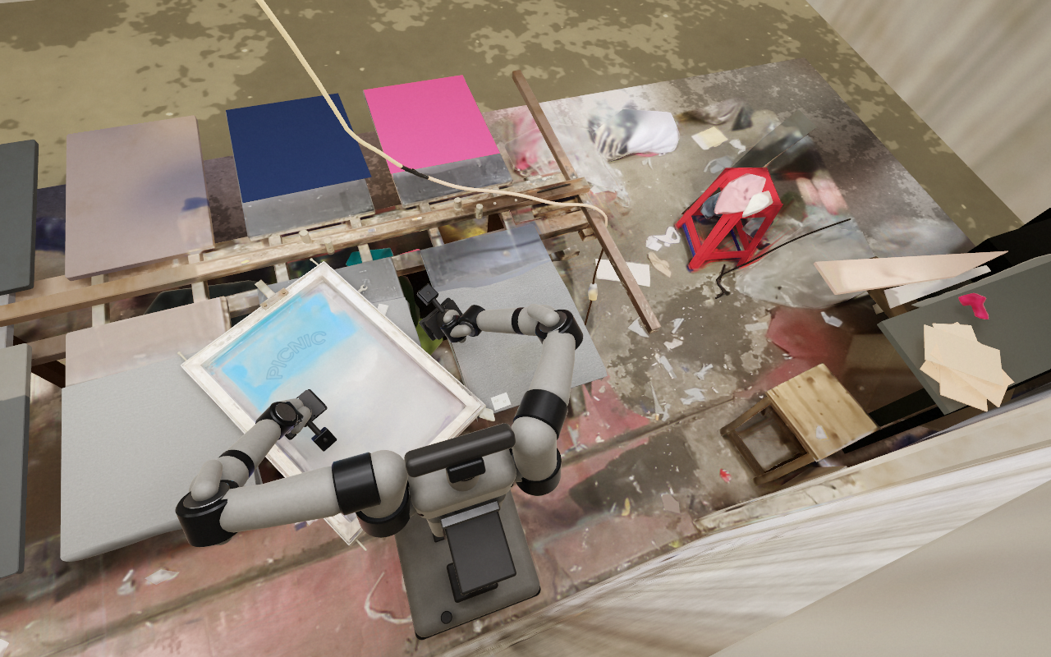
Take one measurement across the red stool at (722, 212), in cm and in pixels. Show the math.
Actual size: about 40.9 cm
Endpoints: (702, 194), (757, 244)
Size in the image = sqrt((757 - 702)^2 + (244 - 194)^2) = 74 px
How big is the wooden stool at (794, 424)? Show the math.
Actual size: about 53.1 cm
Endpoints: (740, 453), (852, 395)
Size in the image = sqrt((852 - 740)^2 + (453 - 395)^2) = 126 px
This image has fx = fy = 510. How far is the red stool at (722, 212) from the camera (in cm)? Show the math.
Depth = focal length * actual size / size in the image = 510 * 40.9 / 74 = 281.9 cm
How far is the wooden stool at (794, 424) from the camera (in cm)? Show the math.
Depth = focal length * actual size / size in the image = 510 * 53.1 / 126 = 214.9 cm
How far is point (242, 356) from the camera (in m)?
1.449
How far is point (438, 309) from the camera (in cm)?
137.7
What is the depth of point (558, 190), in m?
1.852
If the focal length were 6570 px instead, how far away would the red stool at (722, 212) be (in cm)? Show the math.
Depth = focal length * actual size / size in the image = 6570 * 40.9 / 74 = 3631.3 cm
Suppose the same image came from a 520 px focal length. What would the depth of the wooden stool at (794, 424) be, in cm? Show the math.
Depth = focal length * actual size / size in the image = 520 * 53.1 / 126 = 219.1 cm
